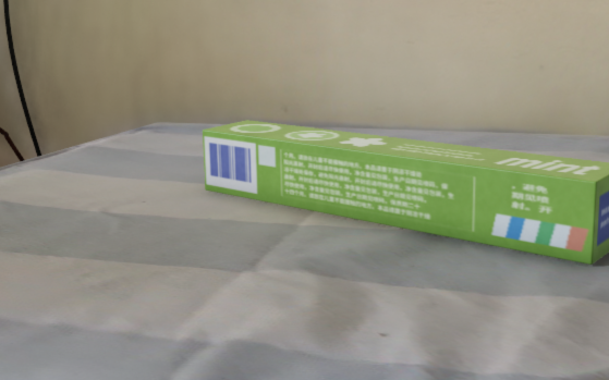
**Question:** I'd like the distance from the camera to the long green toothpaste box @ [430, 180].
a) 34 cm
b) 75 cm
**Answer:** a

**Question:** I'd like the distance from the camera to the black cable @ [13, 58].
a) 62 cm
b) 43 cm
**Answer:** a

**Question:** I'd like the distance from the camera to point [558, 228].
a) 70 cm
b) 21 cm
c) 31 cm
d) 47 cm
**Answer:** c

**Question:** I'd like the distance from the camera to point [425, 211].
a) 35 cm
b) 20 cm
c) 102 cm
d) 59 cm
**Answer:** a

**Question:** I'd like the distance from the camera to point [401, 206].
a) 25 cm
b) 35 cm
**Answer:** b

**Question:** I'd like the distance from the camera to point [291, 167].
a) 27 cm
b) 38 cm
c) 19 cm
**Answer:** b

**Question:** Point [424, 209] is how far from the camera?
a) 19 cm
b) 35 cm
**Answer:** b

